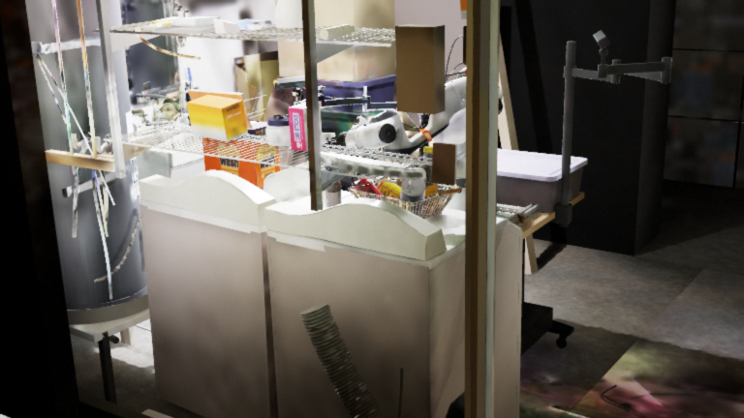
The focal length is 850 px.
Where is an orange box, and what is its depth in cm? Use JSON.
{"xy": [204, 117], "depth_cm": 296.3}
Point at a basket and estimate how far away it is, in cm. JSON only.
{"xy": [443, 194], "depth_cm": 293.0}
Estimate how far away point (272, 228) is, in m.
2.993
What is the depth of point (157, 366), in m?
3.622
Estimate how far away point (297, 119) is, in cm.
275.2
